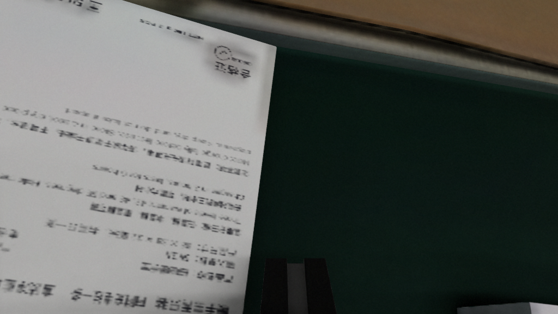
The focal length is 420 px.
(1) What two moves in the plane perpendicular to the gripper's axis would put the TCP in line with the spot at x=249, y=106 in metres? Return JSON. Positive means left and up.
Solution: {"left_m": 0.016, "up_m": 0.045}
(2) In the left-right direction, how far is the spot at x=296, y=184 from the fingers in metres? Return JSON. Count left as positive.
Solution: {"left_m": -0.003}
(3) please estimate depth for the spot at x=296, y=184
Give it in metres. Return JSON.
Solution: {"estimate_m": 0.202}
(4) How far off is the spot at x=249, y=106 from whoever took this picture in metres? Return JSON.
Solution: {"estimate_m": 0.159}
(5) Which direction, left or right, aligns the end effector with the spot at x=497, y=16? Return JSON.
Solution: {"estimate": "right"}
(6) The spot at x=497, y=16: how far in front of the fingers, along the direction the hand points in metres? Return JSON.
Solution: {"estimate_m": 0.191}
